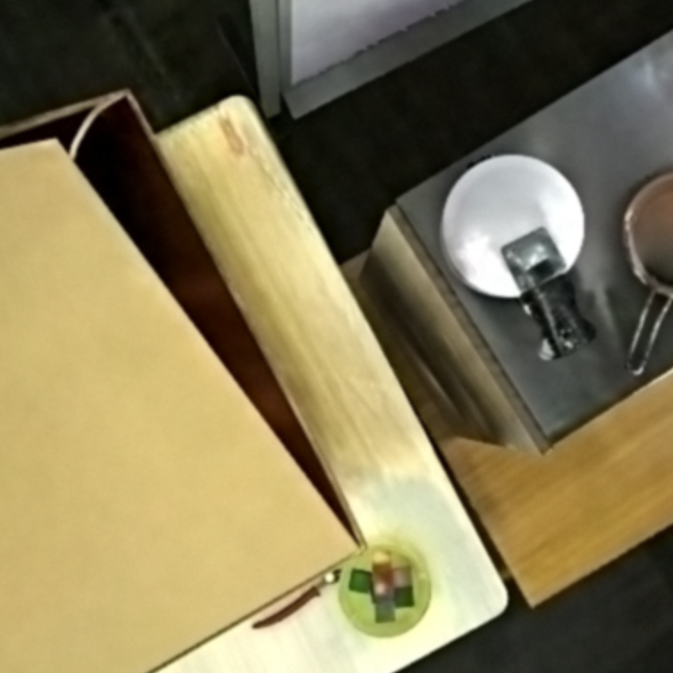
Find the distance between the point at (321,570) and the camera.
I'd say 1.72 meters.
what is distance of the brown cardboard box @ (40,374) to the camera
1.72 meters from the camera.
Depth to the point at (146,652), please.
Somewhere near 1.71 meters.
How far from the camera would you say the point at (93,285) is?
Around 1.73 meters.
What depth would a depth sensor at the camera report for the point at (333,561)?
The camera is 1.72 meters from the point at (333,561).
